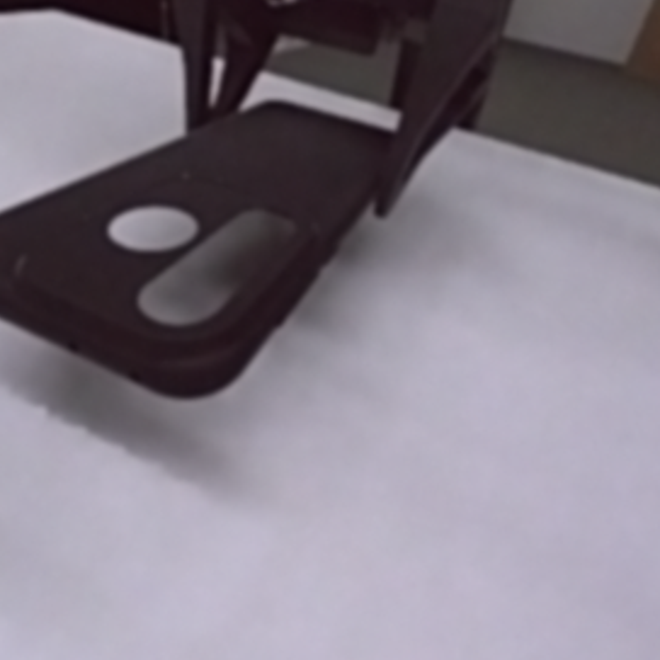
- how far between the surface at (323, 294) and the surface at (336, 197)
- 4.1 cm.
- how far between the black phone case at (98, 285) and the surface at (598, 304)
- 18.7 cm.
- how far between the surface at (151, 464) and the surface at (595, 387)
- 13.7 cm.
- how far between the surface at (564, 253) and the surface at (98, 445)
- 20.5 cm.
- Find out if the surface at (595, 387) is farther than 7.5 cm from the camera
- Yes.
